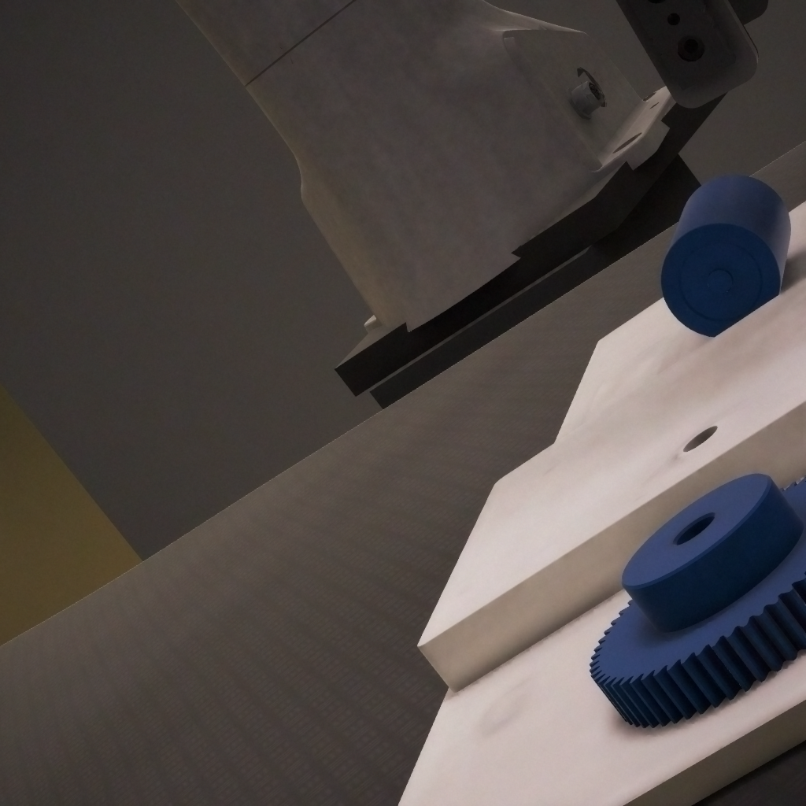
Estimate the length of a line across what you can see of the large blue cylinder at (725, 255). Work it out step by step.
Actual size ≈ 3.3 cm
Opposite edges: (673, 235), (783, 277)
Size in the image = √((783 - 673)² + (277 - 235)²) = 118 px
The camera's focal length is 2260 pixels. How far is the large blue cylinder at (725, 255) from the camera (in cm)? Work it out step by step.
Depth = focal length × actual size / size in the image = 2260 × 3.3 / 118 = 63.2 cm
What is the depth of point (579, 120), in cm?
107.8
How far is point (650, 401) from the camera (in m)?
0.558
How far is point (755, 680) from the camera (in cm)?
38.6
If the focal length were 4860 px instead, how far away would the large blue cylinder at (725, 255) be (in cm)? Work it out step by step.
Depth = focal length × actual size / size in the image = 4860 × 3.3 / 118 = 135.9 cm
